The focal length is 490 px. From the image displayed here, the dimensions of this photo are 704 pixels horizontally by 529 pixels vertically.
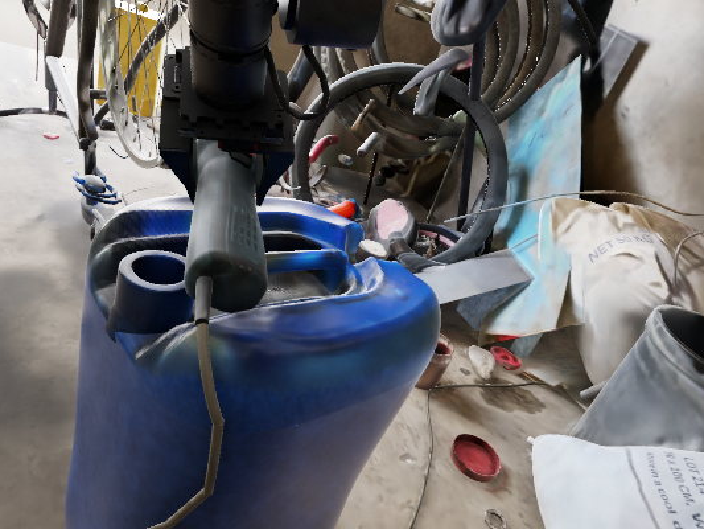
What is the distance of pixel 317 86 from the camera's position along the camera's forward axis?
2095 mm

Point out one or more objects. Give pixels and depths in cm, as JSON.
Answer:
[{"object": "grinder cord", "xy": [202, 349], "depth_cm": 29.2}, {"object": "bicycle", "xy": [53, 46], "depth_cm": 139.5}, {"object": "long grey strip", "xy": [469, 273], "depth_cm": 138.2}, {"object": "red round lid", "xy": [470, 462], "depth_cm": 93.5}, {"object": "stone", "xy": [482, 364], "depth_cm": 121.2}]

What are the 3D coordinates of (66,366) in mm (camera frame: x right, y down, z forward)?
(-482, 173, 824)

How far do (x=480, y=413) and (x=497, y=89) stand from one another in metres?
1.145

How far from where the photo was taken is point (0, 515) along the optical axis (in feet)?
1.973

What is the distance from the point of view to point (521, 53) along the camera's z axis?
180.4cm

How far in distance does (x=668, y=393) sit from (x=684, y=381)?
1.43 inches

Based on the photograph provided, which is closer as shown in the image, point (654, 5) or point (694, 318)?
point (694, 318)

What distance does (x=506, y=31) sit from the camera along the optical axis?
165.5cm

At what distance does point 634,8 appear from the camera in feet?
4.753

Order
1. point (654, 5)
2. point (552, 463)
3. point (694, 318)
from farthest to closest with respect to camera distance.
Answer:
1. point (654, 5)
2. point (694, 318)
3. point (552, 463)

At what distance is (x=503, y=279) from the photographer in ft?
4.374

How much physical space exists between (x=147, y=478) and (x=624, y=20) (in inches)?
68.32

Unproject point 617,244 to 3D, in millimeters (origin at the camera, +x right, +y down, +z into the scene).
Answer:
(629, -48, 1146)

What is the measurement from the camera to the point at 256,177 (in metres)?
0.461

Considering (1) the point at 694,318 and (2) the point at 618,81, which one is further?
(2) the point at 618,81

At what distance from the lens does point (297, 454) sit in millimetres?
394

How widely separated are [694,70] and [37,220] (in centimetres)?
172.9
